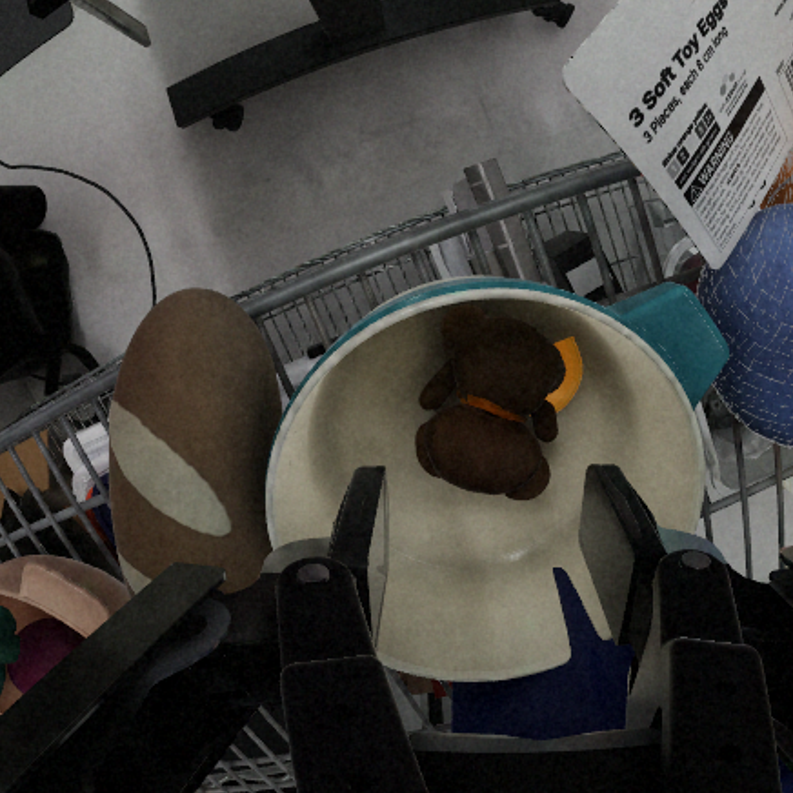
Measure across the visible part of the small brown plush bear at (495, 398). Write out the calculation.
Real size: about 5.4 cm
Endpoints: (469, 490), (519, 320)
Size in pixels = sqrt((519 - 469)^2 + (490 - 320)^2) = 177 px
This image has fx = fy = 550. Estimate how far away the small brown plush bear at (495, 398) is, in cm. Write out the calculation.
Distance = focal length * real size / size in pixels = 550 * 5.4 / 177 = 16.8 cm
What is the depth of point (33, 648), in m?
0.180
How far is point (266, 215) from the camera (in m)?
0.844
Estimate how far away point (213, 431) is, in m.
0.137
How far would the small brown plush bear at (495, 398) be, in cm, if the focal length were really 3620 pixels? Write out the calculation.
Distance = focal length * real size / size in pixels = 3620 * 5.4 / 177 = 110.4 cm
